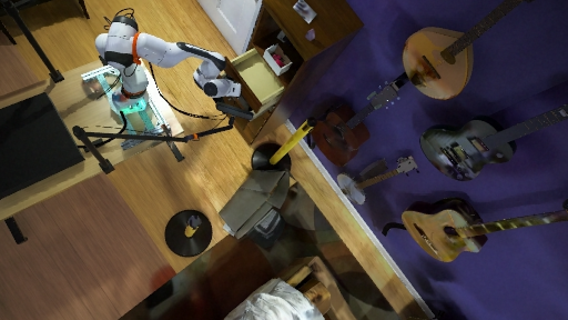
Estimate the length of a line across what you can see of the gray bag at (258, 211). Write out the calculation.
Physical span ≈ 67.1 cm
Edge pixels: (237, 238), (290, 172)
Span in pixels = sqrt((290 - 237)^2 + (238 - 172)^2) = 85 px
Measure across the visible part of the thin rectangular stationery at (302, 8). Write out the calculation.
Physical span ≈ 10.7 cm
Edge pixels: (297, 3), (312, 18)
Span in pixels = sqrt((312 - 297)^2 + (18 - 3)^2) = 21 px
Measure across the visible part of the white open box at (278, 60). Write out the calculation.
Physical span ≈ 16.3 cm
Edge pixels: (268, 47), (286, 71)
Span in pixels = sqrt((286 - 268)^2 + (71 - 47)^2) = 30 px
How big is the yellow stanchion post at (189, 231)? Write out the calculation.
Physical span ≈ 36.5 cm
Edge pixels: (171, 250), (206, 215)
Span in pixels = sqrt((206 - 171)^2 + (250 - 215)^2) = 49 px
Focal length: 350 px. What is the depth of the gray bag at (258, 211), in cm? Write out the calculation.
Depth = focal length * physical span / span in pixels = 350 * 67.1 / 85 = 276.3 cm
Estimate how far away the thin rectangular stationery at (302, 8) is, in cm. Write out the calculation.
Depth = focal length * physical span / span in pixels = 350 * 10.7 / 21 = 178.3 cm
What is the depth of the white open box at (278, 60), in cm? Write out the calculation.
Depth = focal length * physical span / span in pixels = 350 * 16.3 / 30 = 190.2 cm
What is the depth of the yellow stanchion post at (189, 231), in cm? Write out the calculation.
Depth = focal length * physical span / span in pixels = 350 * 36.5 / 49 = 260.7 cm
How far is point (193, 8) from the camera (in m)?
3.262
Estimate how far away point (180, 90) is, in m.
3.030
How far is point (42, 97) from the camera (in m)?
1.945
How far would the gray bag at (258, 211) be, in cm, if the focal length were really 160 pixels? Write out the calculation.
Depth = focal length * physical span / span in pixels = 160 * 67.1 / 85 = 126.3 cm
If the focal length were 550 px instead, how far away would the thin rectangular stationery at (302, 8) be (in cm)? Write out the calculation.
Depth = focal length * physical span / span in pixels = 550 * 10.7 / 21 = 280.2 cm
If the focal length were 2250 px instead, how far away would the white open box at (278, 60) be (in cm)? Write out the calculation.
Depth = focal length * physical span / span in pixels = 2250 * 16.3 / 30 = 1222.5 cm
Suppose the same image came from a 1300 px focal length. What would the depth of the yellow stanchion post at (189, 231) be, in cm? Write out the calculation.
Depth = focal length * physical span / span in pixels = 1300 * 36.5 / 49 = 968.4 cm
